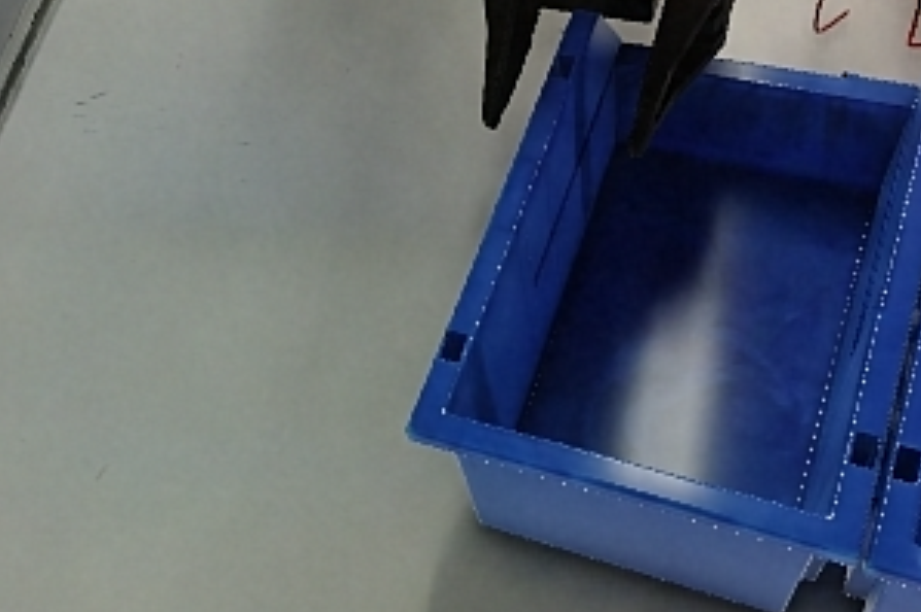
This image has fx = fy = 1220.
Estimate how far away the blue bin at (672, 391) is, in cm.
54.4
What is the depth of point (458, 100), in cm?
64.5
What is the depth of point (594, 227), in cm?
58.6
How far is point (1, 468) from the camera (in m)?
0.60
